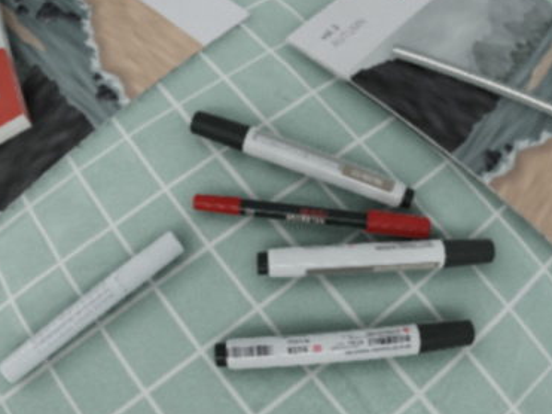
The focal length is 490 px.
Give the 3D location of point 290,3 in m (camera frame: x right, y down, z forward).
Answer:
(0.011, -0.158, 0.361)

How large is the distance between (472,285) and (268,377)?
0.435 ft

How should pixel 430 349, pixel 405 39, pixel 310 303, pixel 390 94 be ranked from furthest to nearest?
pixel 405 39
pixel 390 94
pixel 310 303
pixel 430 349

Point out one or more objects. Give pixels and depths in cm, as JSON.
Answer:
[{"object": "brochure", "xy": [91, 3], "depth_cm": 35.8}, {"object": "white marker", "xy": [100, 301], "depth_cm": 25.3}]

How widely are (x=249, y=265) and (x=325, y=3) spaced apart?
217mm

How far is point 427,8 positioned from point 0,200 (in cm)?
34.0

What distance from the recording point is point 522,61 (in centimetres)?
33.5

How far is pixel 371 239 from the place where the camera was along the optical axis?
286mm

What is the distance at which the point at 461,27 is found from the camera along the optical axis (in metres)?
0.345

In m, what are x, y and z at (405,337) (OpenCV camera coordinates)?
(0.068, 0.068, 0.246)

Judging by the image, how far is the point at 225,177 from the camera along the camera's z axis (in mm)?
300

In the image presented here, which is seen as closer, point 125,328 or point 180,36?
point 125,328

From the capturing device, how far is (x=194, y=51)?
1.104 feet

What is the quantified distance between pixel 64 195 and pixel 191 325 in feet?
0.384

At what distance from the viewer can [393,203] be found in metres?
0.284

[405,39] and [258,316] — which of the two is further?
[405,39]

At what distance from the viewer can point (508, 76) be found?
327mm

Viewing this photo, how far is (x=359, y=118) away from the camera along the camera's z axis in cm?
32.0
